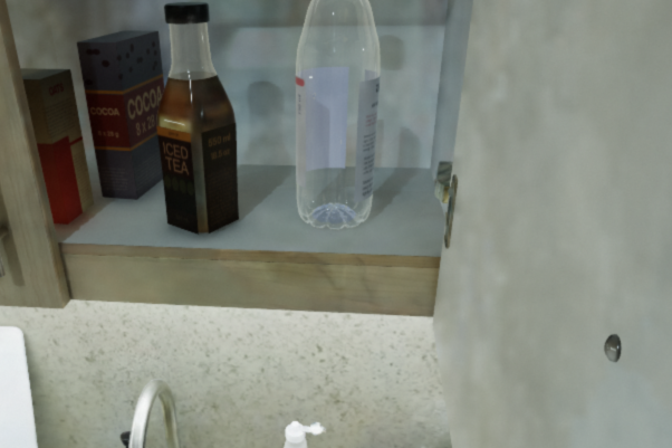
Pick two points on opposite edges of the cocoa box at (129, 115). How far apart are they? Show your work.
Actual span ≈ 18.2 cm
Opposite edges: (116, 32), (143, 194)
Span in the image = √((143 − 116)² + (194 − 32)²) = 164 px
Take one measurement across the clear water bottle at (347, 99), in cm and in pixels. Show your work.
Actual span ≈ 7.9 cm
Opposite edges: (296, 99), (378, 99)
Span in the image = 378 − 296 = 82 px
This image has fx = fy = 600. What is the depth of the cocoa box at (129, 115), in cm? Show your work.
Depth = focal length × actual span / span in the image = 600 × 18.2 / 164 = 66.6 cm
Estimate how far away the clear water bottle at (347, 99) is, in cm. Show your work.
Depth = focal length × actual span / span in the image = 600 × 7.9 / 82 = 57.8 cm
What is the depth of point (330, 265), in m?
0.592
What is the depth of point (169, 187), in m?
0.625
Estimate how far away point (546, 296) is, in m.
0.245
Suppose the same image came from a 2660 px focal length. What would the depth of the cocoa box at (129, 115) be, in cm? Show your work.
Depth = focal length × actual span / span in the image = 2660 × 18.2 / 164 = 295.2 cm
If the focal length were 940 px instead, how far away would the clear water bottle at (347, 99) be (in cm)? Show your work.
Depth = focal length × actual span / span in the image = 940 × 7.9 / 82 = 90.6 cm
